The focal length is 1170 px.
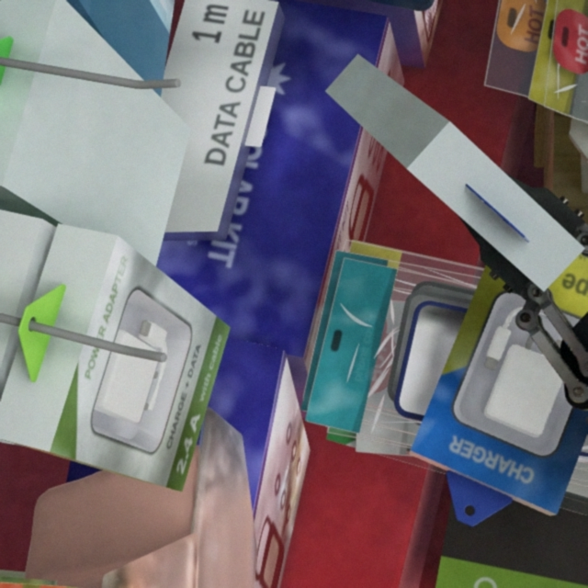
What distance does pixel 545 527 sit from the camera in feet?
2.999

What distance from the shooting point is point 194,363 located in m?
0.578

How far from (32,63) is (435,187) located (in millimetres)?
177

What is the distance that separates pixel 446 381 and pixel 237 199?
0.205 m

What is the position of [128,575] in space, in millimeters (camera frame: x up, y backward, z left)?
(-148, -613, 87)

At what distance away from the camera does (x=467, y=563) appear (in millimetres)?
918

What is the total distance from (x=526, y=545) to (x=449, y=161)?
0.495 meters

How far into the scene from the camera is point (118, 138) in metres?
0.566

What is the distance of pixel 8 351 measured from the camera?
18.47 inches

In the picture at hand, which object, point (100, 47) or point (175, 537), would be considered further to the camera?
point (175, 537)

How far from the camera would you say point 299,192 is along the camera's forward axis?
0.796m

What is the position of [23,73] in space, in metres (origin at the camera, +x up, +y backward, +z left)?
(0.092, -0.489, 0.113)

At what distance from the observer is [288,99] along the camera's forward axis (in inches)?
31.86

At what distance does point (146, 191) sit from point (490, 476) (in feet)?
0.850

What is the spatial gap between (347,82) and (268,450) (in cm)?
25.9

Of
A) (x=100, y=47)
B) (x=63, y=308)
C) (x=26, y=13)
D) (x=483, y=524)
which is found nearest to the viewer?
(x=63, y=308)

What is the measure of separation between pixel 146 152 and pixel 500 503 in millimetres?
293

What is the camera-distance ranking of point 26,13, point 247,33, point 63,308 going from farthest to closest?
1. point 247,33
2. point 26,13
3. point 63,308

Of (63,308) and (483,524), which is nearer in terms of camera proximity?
(63,308)

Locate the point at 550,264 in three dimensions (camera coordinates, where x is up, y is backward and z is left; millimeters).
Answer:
(14, -532, -117)

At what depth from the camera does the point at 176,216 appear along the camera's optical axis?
77.7 centimetres

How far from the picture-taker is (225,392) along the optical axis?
2.483ft

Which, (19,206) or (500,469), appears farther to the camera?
(500,469)
